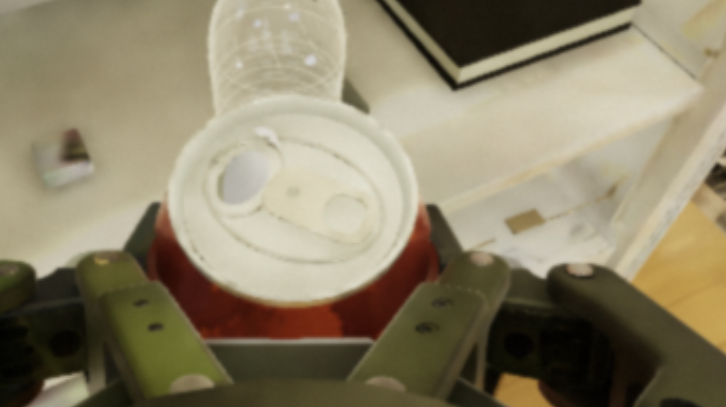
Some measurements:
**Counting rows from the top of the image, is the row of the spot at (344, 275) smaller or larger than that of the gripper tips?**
larger

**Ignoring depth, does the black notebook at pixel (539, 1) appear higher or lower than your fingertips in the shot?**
higher

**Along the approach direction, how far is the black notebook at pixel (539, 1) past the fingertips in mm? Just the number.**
343

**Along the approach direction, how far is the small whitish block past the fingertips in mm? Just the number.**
236

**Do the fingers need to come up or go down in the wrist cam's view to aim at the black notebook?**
up

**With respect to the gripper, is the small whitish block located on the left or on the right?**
left

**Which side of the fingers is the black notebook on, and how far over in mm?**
right: 178

